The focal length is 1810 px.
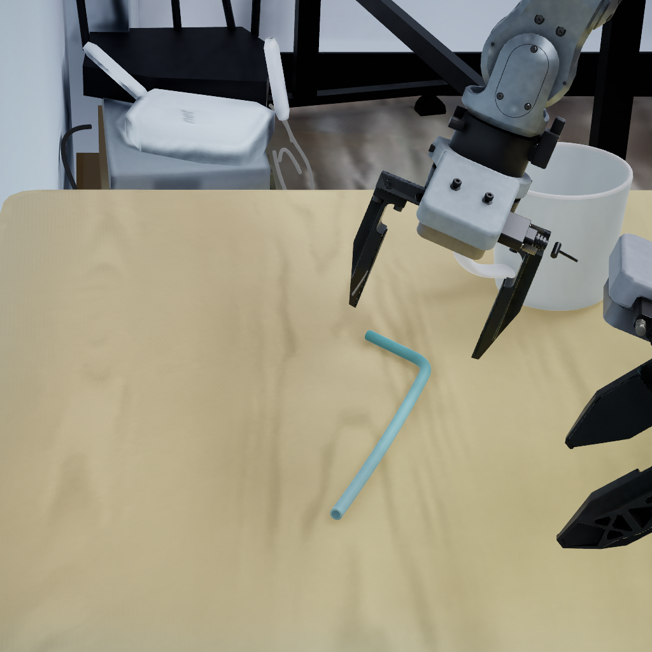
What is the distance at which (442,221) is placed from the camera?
1029 millimetres

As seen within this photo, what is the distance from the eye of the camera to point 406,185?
3.595ft

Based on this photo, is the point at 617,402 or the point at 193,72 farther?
the point at 193,72

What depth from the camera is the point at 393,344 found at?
1.19m

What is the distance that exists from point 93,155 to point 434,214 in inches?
68.12

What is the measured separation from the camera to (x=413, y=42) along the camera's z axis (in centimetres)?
282.0

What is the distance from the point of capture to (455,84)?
2.68 metres

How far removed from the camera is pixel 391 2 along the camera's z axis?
9.605ft

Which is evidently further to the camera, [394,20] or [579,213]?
[394,20]

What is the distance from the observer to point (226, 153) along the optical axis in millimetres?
2347

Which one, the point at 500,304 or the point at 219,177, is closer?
the point at 500,304

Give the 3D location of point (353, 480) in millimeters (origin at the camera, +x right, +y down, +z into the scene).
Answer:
(16, 89, 1047)

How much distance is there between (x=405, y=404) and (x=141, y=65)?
1507 millimetres

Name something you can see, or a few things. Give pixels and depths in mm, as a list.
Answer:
- teal bent straw (345, 502): 1027 mm
- black metal stand (464, 72): 2641 mm
- white router (195, 121): 2406 mm

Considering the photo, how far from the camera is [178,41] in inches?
103.55

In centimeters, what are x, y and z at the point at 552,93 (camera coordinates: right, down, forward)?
(13.3, -13.7, 106.7)

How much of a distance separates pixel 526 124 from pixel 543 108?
1.3 centimetres

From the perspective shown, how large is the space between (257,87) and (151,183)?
0.26m
